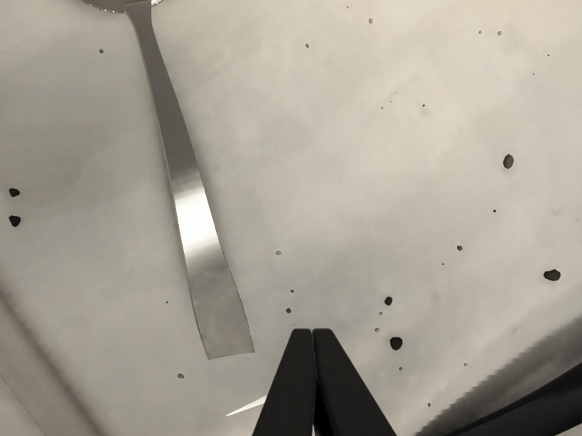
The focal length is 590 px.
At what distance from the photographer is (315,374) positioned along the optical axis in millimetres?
115

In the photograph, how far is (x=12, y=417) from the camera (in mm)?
147

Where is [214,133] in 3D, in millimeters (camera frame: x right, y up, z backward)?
(-23, 25, -175)

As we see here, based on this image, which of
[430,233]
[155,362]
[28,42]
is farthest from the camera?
[430,233]

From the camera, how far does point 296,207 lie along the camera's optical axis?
18.5cm

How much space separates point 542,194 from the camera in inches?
8.23

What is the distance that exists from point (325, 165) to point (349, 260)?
3.2 centimetres

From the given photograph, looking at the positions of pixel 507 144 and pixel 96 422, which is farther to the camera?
pixel 507 144

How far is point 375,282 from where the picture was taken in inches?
7.71

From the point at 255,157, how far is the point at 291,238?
28 millimetres

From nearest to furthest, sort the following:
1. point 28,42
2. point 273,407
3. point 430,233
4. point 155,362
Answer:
1. point 273,407
2. point 28,42
3. point 155,362
4. point 430,233

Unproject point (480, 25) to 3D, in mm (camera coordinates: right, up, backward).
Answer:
(62, 63, -195)

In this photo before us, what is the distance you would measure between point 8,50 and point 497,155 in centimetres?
15.6

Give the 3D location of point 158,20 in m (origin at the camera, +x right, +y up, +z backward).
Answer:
(-0.038, 0.057, -0.167)

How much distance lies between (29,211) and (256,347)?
0.08 m

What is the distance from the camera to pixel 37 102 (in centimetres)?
16.1

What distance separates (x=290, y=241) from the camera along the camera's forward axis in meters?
0.19

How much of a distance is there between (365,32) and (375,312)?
0.297ft

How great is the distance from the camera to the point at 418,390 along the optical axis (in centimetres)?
20.5

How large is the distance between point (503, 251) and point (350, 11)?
97mm

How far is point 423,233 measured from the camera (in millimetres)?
199

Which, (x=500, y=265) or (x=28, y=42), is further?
(x=500, y=265)

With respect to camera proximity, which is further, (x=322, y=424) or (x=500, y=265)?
(x=500, y=265)
